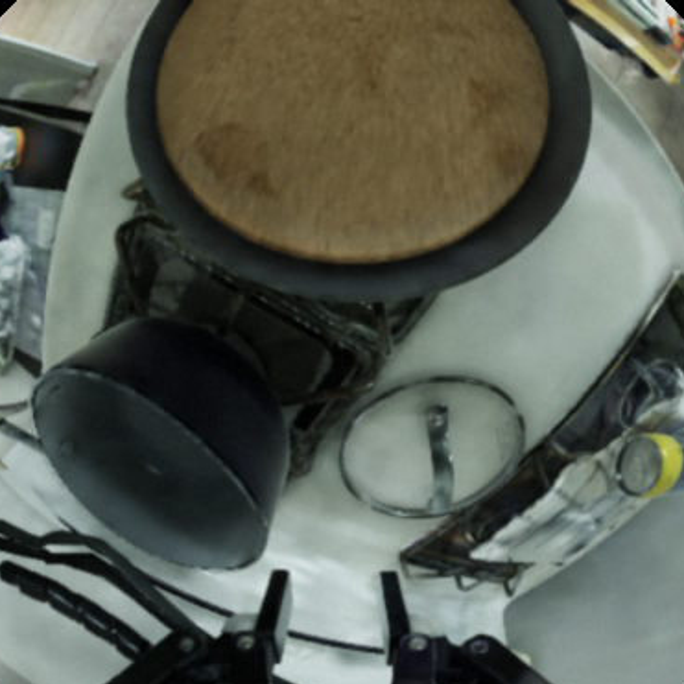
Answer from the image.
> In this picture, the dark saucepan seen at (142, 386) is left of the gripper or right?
Left, as far as I can tell.
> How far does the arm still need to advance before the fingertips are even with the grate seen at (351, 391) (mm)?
About 91mm.
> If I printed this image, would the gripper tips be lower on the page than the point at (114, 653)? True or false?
False.
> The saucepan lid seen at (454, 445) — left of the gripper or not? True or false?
False
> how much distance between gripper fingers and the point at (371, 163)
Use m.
roughly 0.177m
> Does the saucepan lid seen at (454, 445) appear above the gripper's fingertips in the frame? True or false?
True.
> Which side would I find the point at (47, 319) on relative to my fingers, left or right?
I'd say left.
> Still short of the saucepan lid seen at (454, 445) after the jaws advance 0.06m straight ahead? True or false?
True
